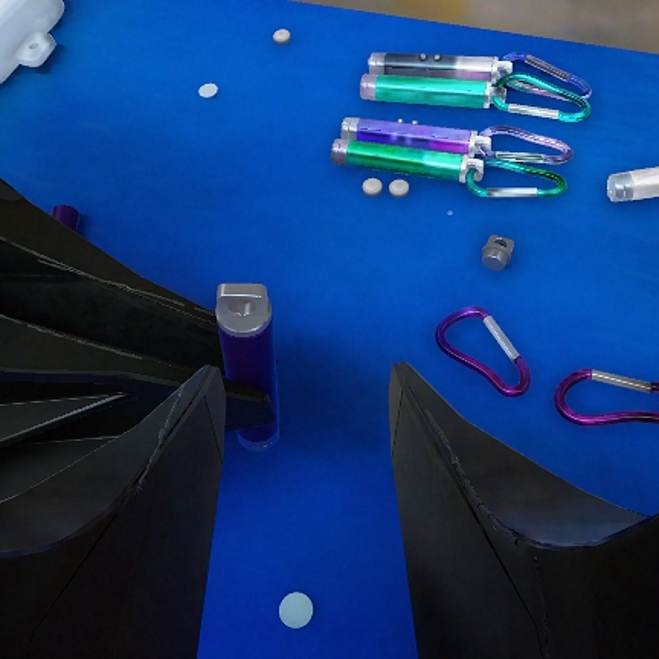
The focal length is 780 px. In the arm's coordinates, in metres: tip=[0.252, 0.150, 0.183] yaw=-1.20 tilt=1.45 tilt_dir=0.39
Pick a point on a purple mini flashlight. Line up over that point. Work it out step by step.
Purple mini flashlight: at (250, 371)
Spot straight below the gripper: (368, 564)
Error right in the image ≈ -0.018 m
Error up in the image ≈ 0.017 m
Image right, in the arm's axes = (cos(yaw), sin(yaw)) = (cos(-1.20), sin(-1.20)) = (0.362, -0.932)
Image up, in the arm's axes = (-sin(yaw), cos(yaw)) = (0.932, 0.362)
Move = error right × image right + error up × image up = -0.018 × (0.362, -0.932) + 0.017 × (0.932, 0.362) = (0.009, 0.023) m
Target = tip + move = (0.252, 0.150) + (0.009, 0.023) = (0.261, 0.173) m
Distance to move = √(0.009² + 0.023²) = 0.025 m
Lined up to begin with (within 0.02 m)? 0.025 ≥ 0.02, so no
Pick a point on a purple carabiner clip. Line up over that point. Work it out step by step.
Purple carabiner clip: at (502, 386)
Spot straight below the gripper: (368, 564)
Error right in the image ≈ 0.055 m
Error up in the image ≈ 0.065 m
Image right, in the arm's axes = (cos(yaw), sin(yaw)) = (cos(-1.20), sin(-1.20)) = (0.362, -0.932)
Image up, in the arm's axes = (-sin(yaw), cos(yaw)) = (0.932, 0.362)
Move = error right × image right + error up × image up = 0.055 × (0.362, -0.932) + 0.065 × (0.932, 0.362) = (0.080, -0.028) m
Target = tip + move = (0.252, 0.150) + (0.080, -0.028) = (0.332, 0.122) m
Distance to move = √(0.080² + (-0.028)²) = 0.085 m
Lined up to begin with (within 0.02 m)? 0.085 ≥ 0.02, so no
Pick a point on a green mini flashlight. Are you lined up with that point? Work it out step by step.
Green mini flashlight: at (438, 165)
Spot straight below the gripper: (368, 564)
Error right in the image ≈ 0.039 m
Error up in the image ≈ 0.176 m
Image right, in the arm's axes = (cos(yaw), sin(yaw)) = (cos(-1.20), sin(-1.20)) = (0.362, -0.932)
Image up, in the arm's axes = (-sin(yaw), cos(yaw)) = (0.932, 0.362)
Move = error right × image right + error up × image up = 0.039 × (0.362, -0.932) + 0.176 × (0.932, 0.362) = (0.178, 0.027) m
Target = tip + move = (0.252, 0.150) + (0.178, 0.027) = (0.430, 0.177) m
Distance to move = √(0.178² + 0.027²) = 0.180 m
Lined up (within 0.02 m)? 0.180 ≥ 0.02, so no
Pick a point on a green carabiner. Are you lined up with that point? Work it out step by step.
Green carabiner: at (580, 99)
Spot straight below the gripper: (368, 564)
Error right in the image ≈ 0.110 m
Error up in the image ≈ 0.214 m
Image right, in the arm's axes = (cos(yaw), sin(yaw)) = (cos(-1.20), sin(-1.20)) = (0.362, -0.932)
Image up, in the arm's axes = (-sin(yaw), cos(yaw)) = (0.932, 0.362)
Move = error right × image right + error up × image up = 0.110 × (0.362, -0.932) + 0.214 × (0.932, 0.362) = (0.239, -0.025) m
Target = tip + move = (0.252, 0.150) + (0.239, -0.025) = (0.491, 0.125) m
Distance to move = √(0.239² + (-0.025)²) = 0.240 m
Lined up (within 0.02 m)? 0.240 ≥ 0.02, so no
